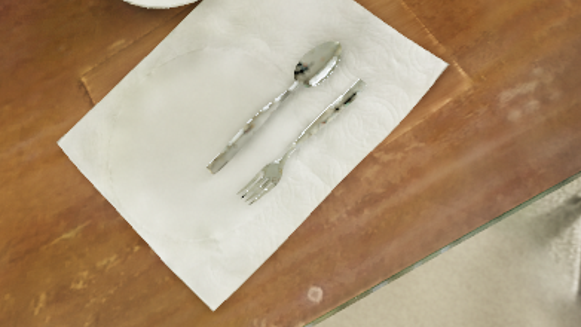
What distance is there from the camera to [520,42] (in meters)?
0.71

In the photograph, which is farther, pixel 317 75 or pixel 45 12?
pixel 45 12

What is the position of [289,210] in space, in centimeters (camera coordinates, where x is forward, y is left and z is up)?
(68.4, 0.2, -4.8)

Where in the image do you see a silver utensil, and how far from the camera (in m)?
(312, 73), 0.733 m

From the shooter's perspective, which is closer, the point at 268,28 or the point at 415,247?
the point at 415,247

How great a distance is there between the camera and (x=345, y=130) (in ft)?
2.31

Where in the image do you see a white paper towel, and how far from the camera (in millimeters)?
(207,101), 747 millimeters

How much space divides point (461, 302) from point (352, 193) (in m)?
0.80

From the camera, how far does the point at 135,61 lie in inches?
30.92

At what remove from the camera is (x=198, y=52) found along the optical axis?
77.1 centimetres

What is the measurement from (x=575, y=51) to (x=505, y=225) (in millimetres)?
789

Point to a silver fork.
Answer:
(275, 170)

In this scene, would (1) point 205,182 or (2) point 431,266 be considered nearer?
(1) point 205,182

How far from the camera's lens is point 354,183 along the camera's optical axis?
68.4cm

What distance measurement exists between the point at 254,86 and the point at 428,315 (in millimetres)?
825

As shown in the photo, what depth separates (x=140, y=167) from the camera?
2.404ft

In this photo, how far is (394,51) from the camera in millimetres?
725

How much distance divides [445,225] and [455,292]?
2.603ft

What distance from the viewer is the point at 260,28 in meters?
0.77

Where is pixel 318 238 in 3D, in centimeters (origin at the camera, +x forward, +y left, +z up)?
(67.0, -2.8, -7.6)
